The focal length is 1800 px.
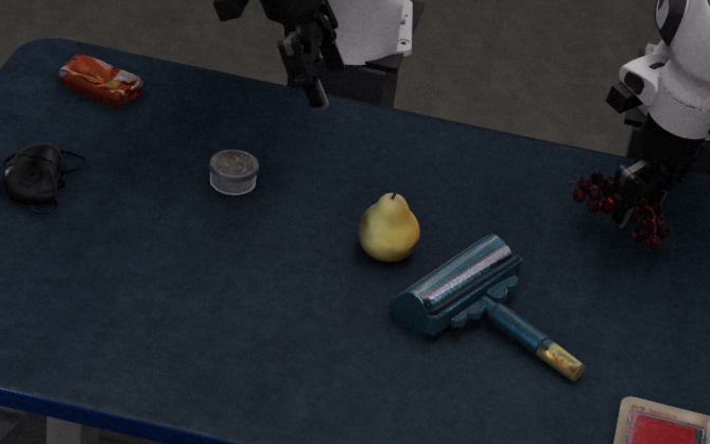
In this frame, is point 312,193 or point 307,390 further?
point 312,193

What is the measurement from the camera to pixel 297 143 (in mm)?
2398

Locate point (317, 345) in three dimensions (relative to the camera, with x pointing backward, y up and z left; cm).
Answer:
(-207.3, -14.2, 4.3)

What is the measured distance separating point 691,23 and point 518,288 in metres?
0.391

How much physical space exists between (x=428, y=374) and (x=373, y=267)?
0.200 m

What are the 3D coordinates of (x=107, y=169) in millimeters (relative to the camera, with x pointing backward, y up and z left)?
(-2304, 67, 317)

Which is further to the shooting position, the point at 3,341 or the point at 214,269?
the point at 214,269

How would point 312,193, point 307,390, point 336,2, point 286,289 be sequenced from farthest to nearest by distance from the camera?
point 336,2 > point 312,193 > point 286,289 > point 307,390

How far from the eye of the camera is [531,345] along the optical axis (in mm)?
2084

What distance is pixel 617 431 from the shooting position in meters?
2.001

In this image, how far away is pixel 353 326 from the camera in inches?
82.96

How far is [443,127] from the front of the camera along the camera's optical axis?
2.469 m

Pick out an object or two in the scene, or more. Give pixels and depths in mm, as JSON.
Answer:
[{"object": "yellow pear", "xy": [398, 234], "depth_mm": 2172}, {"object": "teal lint roller", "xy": [496, 274], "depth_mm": 2151}]

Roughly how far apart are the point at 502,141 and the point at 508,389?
508mm

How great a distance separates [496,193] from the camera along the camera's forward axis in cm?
235.7

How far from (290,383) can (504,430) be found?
24.5 centimetres

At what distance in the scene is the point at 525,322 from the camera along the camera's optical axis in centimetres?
210.0

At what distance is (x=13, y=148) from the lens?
2319 mm
